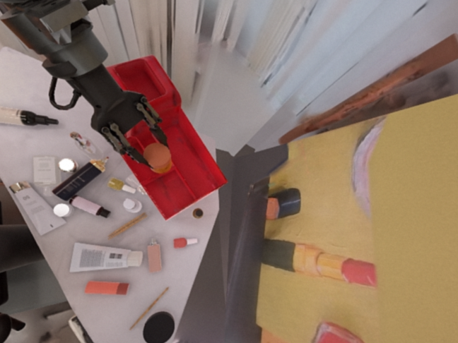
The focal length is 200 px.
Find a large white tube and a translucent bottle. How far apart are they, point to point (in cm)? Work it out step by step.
Large white tube: pixel (82, 252), depth ≈ 55.5 cm
Translucent bottle: pixel (41, 163), depth ≈ 53.5 cm
Gap across the image ≈ 26.2 cm
Depth gap = 55.5 - 53.5 = 2.0 cm
Total distance = √(gap across the image² + depth gap²) = √(26.2² + 2.0²) = 26.3 cm
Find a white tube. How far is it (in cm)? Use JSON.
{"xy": [44, 221], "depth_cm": 53.5}
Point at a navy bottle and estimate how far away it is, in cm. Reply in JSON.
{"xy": [70, 190], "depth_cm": 54.0}
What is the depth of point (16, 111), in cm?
51.7
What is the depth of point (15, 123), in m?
0.528
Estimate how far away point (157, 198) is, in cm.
51.5
